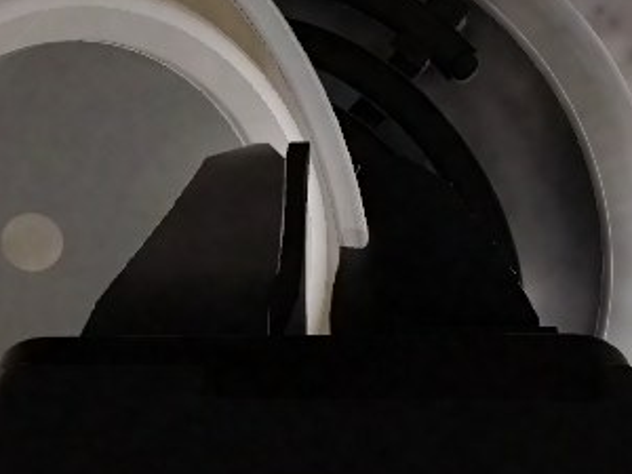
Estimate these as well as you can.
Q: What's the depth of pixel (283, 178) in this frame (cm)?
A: 9 cm
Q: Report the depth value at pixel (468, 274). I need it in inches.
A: 3 in
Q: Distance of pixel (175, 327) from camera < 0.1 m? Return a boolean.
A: true
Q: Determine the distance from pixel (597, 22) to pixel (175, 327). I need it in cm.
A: 10 cm
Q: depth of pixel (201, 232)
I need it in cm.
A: 8 cm
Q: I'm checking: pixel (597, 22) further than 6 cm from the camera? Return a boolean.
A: true
